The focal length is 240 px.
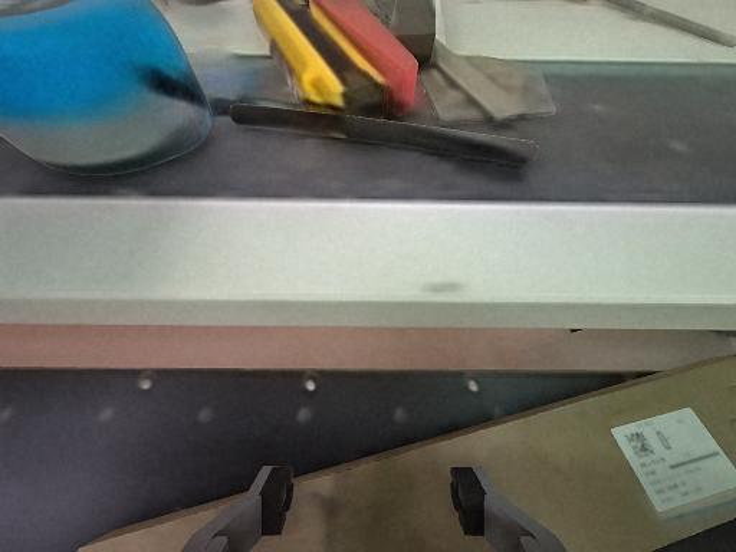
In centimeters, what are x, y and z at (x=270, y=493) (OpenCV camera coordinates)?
(-4.1, 9.3, 10.2)

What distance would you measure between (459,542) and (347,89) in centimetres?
22.7

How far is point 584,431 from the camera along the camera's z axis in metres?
0.15

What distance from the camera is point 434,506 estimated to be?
0.13 m

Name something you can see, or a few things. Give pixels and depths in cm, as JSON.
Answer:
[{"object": "yellow utility knife", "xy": [319, 59], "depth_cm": 10.9}, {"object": "thin dark grey rod", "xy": [486, 143], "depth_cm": 9.4}, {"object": "flat grey-beige plate", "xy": [523, 97], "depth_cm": 12.1}]

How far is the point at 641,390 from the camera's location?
164 mm

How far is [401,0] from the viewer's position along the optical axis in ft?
0.45

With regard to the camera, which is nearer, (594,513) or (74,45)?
(74,45)

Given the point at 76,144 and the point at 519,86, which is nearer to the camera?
the point at 76,144

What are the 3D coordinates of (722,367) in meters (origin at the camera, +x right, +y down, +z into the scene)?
(0.255, 0.066, 0.172)

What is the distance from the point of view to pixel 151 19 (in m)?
0.08

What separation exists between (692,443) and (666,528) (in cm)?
5.5

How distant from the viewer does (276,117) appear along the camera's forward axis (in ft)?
0.33

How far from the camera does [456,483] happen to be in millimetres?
112

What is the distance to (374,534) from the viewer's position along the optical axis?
129 mm

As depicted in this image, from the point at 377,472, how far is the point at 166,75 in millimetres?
206

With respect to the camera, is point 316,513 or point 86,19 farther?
point 316,513
